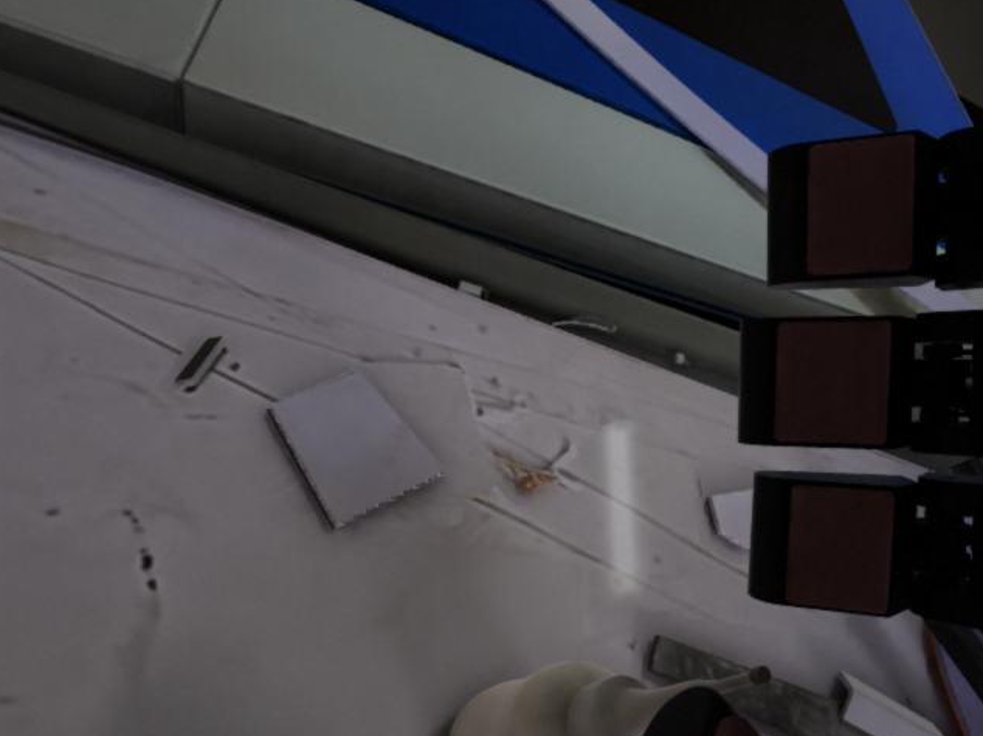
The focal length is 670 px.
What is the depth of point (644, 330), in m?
0.34
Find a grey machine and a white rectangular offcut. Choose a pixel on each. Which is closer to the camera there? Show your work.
Grey machine: at (625, 313), depth ≈ 32.6 cm
White rectangular offcut: at (380, 464), depth ≈ 24.2 cm
Depths: 24.2 < 32.6
Closer: white rectangular offcut
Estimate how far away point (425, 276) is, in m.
0.30
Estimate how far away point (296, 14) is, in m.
0.43
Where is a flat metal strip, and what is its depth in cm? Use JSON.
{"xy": [796, 716], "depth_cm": 26.6}
